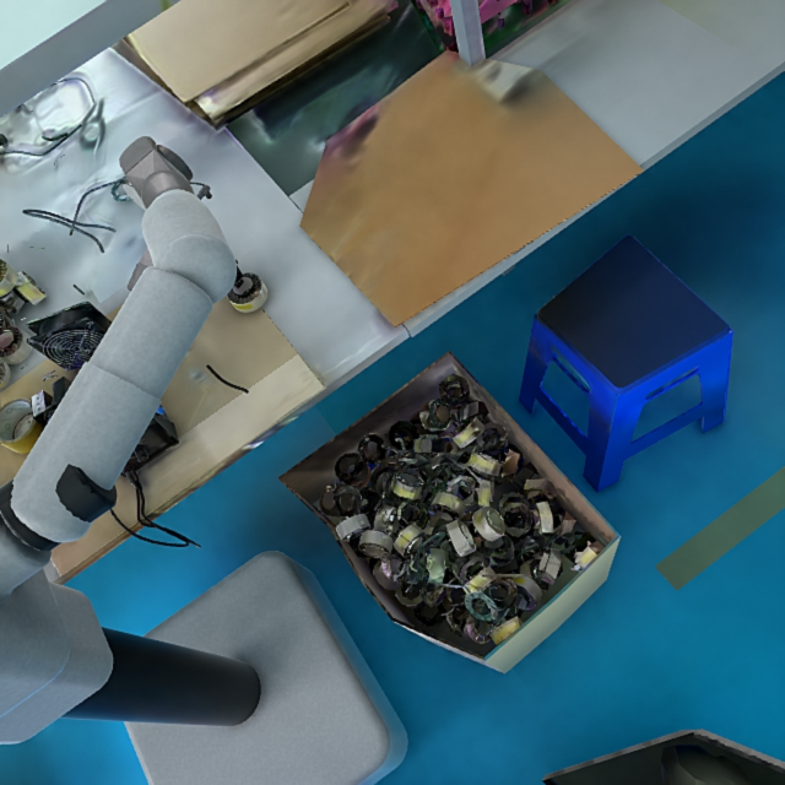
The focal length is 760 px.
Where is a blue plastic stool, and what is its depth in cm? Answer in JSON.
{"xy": [595, 333], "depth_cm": 150.8}
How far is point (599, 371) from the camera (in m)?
1.47
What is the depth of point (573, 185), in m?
1.31
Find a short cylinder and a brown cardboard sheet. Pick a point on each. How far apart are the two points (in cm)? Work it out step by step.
Short cylinder: at (28, 291), depth ≈ 143.7 cm
Brown cardboard sheet: at (385, 225), depth ≈ 136.9 cm
Offset across the image ≈ 68.8 cm
Depth offset = 143.7 - 136.9 = 6.8 cm
Straight-line distance = sqrt(offset across the image^2 + depth offset^2) = sqrt(68.8^2 + 6.8^2) = 69.1 cm
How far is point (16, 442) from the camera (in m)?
1.30
